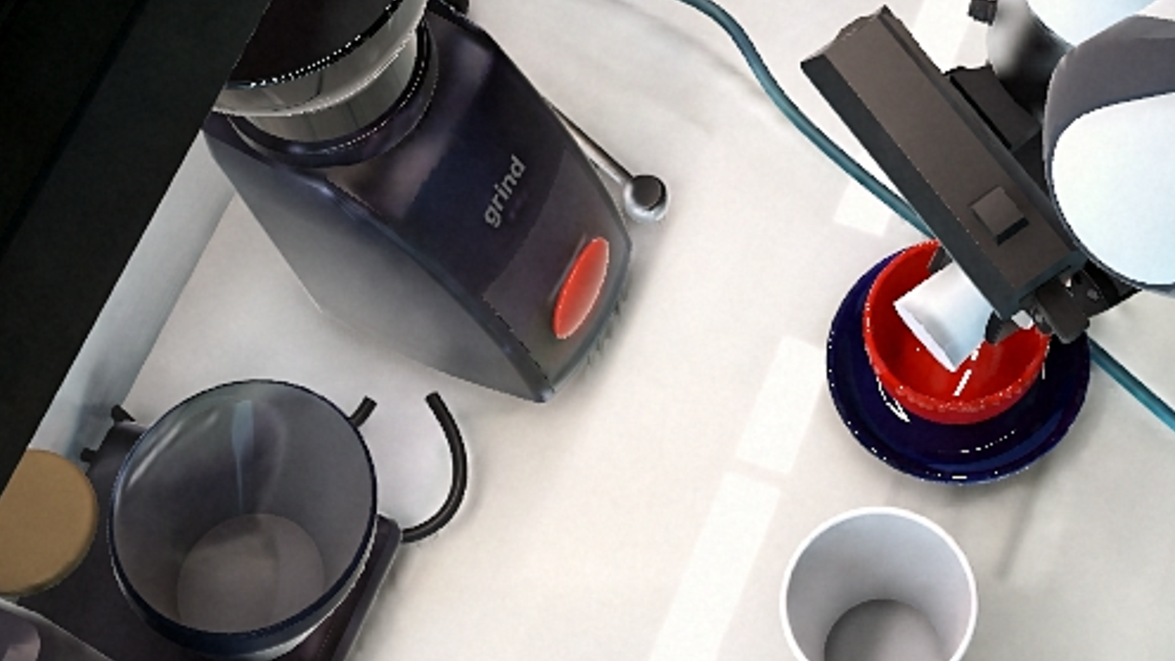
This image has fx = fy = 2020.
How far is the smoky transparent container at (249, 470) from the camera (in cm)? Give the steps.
Actual span ~ 13.2 cm
Edge pixels: (142, 618), (345, 414)
Apparent span = sqrt((345 - 142)**2 + (618 - 414)**2) = 288 px
Distance = focal length * actual span / apparent span = 2020 * 13.2 / 288 = 92.6 cm
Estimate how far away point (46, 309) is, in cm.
40.3
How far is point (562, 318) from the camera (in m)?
1.017
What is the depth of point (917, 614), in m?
1.007
